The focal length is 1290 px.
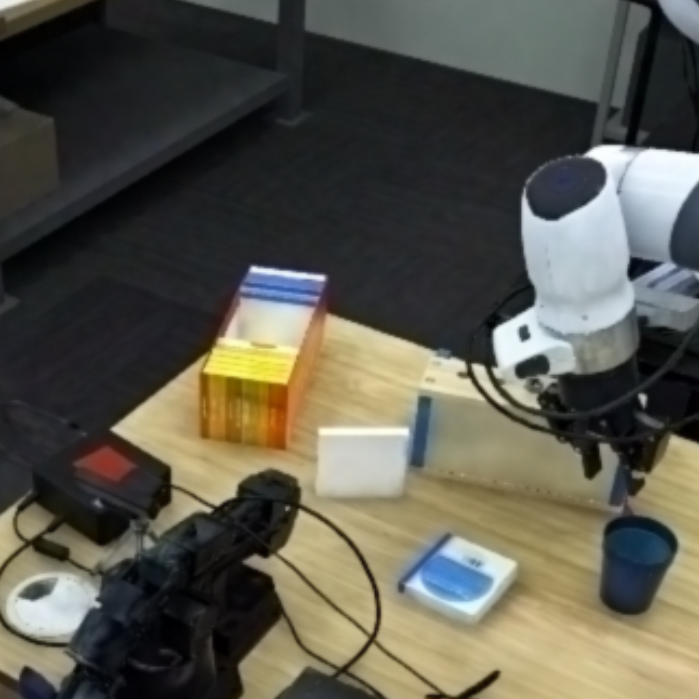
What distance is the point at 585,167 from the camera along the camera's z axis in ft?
3.602

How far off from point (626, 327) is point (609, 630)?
35.0 centimetres

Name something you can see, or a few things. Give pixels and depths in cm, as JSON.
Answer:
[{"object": "small white slab", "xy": [345, 468], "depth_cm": 144.6}, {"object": "long colourful box", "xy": [271, 416], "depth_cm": 151.1}, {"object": "short dark blue cup", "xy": [648, 548], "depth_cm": 135.6}]

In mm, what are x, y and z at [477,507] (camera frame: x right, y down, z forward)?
(146, 181, 1470)

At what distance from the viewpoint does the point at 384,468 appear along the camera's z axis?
1.450m

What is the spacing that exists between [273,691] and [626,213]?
1.805 ft

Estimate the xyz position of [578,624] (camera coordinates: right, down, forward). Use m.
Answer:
(0.236, 0.284, 1.322)

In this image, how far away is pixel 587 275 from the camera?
1.103m

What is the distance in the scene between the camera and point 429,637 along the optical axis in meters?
1.292

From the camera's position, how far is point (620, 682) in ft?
4.126

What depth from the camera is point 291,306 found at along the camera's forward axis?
65.19 inches

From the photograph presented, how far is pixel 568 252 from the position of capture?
1.091 metres

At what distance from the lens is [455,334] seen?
3.290m
